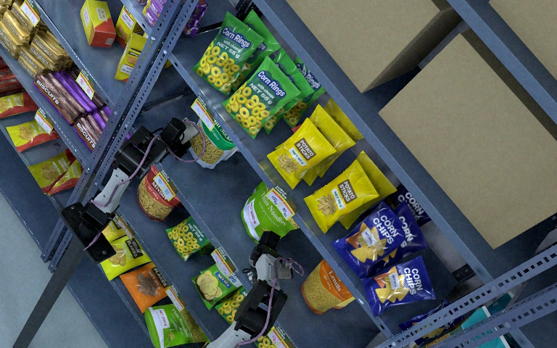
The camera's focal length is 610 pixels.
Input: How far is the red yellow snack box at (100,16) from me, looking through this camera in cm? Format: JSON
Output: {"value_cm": 223}
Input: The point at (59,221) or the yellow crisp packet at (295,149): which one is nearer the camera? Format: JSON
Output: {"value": "yellow crisp packet at (295,149)"}
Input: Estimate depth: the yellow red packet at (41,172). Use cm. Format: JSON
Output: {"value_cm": 269}
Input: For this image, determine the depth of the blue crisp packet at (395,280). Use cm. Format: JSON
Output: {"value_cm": 168}
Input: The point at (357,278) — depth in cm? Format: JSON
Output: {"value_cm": 175}
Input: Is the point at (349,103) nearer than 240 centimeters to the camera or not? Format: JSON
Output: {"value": true}
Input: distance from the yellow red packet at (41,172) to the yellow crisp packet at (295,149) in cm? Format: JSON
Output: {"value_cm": 145}
